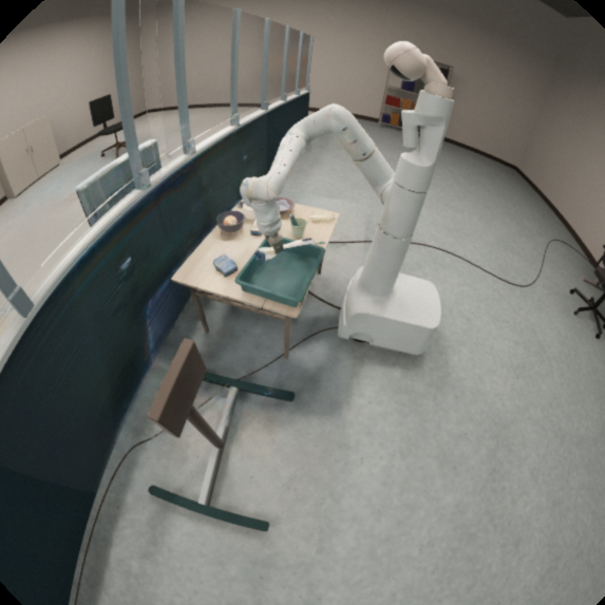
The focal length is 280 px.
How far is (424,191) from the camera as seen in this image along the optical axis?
35.98 inches

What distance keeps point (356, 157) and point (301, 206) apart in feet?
2.135

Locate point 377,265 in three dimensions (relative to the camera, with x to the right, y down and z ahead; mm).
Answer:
(329, -164, 1206)

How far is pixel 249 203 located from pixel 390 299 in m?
0.840

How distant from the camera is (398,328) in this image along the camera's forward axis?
1.329 m

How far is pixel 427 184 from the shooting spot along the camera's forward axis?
88.9cm

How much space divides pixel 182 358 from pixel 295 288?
649 millimetres

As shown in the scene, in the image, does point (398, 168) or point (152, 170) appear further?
point (152, 170)

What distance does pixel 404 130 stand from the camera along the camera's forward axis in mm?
794

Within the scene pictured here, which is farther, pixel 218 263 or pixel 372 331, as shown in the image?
pixel 372 331

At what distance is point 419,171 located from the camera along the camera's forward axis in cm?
84.8

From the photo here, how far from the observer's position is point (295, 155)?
874 mm

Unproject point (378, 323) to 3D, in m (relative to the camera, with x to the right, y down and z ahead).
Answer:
(0.370, 0.102, 1.338)

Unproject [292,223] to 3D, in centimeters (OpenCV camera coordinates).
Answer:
(-4.6, -37.9, 131.6)

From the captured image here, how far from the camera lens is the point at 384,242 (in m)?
1.112

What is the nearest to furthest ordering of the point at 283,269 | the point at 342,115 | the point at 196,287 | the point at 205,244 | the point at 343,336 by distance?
the point at 342,115
the point at 196,287
the point at 283,269
the point at 205,244
the point at 343,336

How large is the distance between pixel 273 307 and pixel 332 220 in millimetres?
685

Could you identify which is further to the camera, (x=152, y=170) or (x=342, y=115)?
(x=152, y=170)

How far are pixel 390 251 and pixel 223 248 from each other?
0.758 metres

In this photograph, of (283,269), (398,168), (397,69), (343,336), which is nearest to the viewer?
(397,69)

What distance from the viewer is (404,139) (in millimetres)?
823

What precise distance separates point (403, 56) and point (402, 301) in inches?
43.22

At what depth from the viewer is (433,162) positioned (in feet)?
2.697
